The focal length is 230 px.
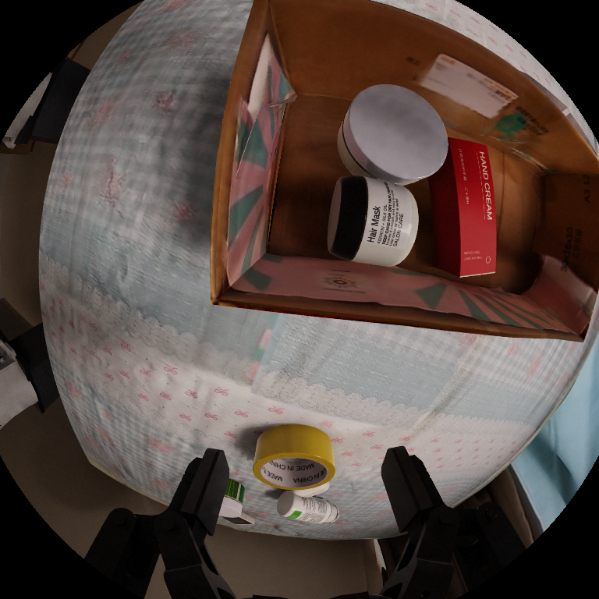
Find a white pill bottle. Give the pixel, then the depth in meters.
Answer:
[295, 506], 0.255 meters

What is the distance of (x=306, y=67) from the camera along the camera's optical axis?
0.10 m

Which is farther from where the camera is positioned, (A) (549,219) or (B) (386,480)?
(A) (549,219)

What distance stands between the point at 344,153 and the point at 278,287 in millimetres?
104

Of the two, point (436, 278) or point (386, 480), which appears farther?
point (436, 278)

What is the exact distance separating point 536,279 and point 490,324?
0.554ft

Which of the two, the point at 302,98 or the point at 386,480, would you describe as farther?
the point at 302,98

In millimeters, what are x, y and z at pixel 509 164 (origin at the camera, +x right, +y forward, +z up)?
(208, 134, 133)

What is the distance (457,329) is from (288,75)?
0.613 ft

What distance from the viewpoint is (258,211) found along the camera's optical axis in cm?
12.4

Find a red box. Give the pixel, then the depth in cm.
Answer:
(456, 204), 12.3 cm

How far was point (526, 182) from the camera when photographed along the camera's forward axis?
137 mm

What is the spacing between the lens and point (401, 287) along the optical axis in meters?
0.12

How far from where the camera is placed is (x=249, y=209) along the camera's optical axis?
0.350 feet

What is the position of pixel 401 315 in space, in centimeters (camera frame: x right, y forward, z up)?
(4.0, 8.6, -0.6)

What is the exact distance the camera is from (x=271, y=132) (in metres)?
0.10

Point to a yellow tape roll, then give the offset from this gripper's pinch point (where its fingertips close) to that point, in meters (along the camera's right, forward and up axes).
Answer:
(271,465), offset (-0.039, 0.151, -0.134)

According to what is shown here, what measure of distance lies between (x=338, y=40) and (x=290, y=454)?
32.6 centimetres

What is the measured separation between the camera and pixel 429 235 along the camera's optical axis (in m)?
0.16

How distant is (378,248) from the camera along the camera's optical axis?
12.0 cm
